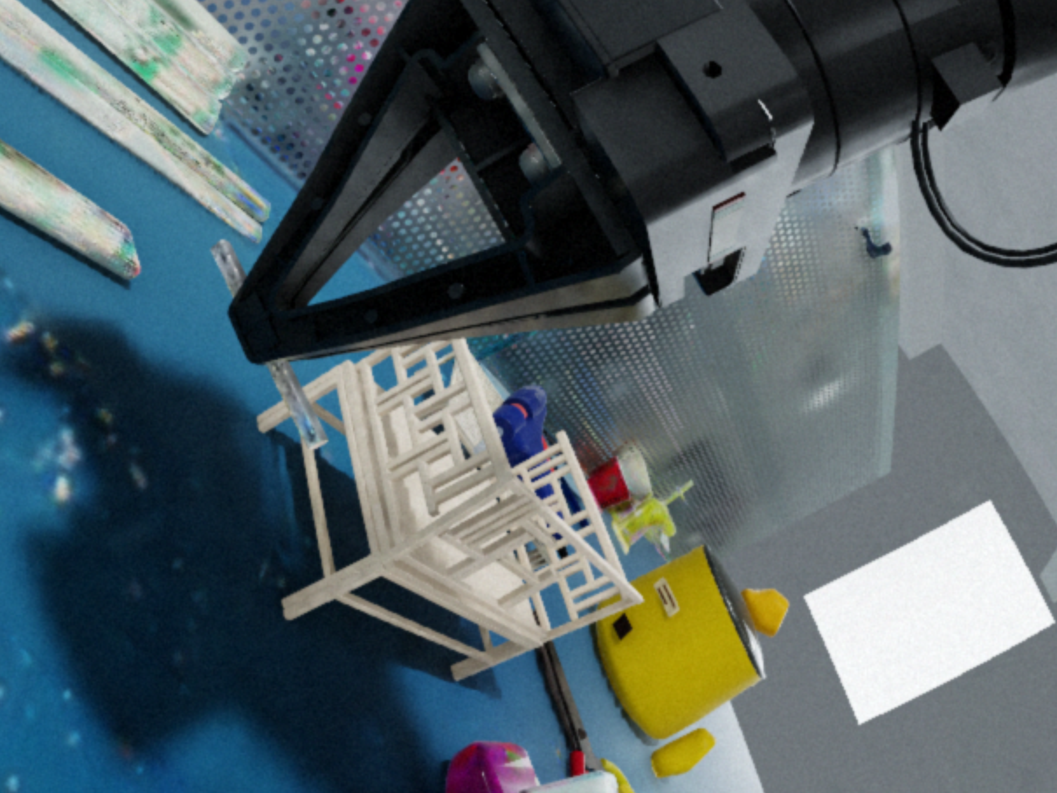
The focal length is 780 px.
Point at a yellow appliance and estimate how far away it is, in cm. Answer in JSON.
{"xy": [687, 673], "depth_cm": 64.4}
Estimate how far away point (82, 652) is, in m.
0.19
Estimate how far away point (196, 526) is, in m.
0.27
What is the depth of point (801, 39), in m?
0.10
